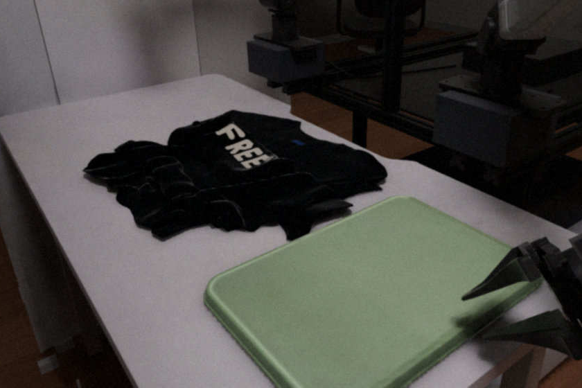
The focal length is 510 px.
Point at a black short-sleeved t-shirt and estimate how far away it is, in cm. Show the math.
Position in the image: (164, 188)
Endpoints: (83, 171), (385, 178)
Size in pixels = √((385 - 83)² + (178 - 171)²) = 302 px
Actual size ≈ 53.2 cm
Distance from the camera = focal length × actual size / size in pixels = 510 × 53.2 / 302 = 89.8 cm
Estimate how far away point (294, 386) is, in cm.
48.5
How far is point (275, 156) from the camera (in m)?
0.908
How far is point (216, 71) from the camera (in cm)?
157.1
